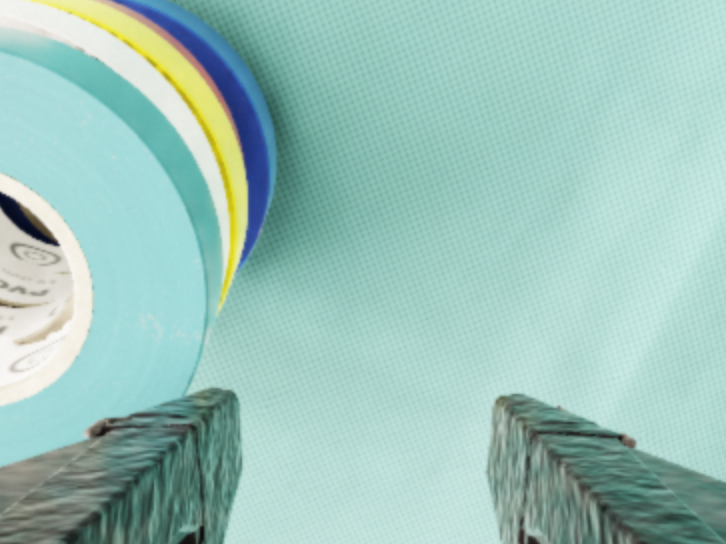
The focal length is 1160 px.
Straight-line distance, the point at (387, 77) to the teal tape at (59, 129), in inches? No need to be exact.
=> 5 in
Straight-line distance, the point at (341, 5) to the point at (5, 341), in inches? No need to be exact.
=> 4 in
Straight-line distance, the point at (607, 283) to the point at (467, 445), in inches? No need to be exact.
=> 2 in
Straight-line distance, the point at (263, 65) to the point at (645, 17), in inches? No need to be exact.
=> 3 in
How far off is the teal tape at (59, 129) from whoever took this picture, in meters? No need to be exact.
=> 0.17 m
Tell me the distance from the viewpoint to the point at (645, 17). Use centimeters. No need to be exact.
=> 26 cm
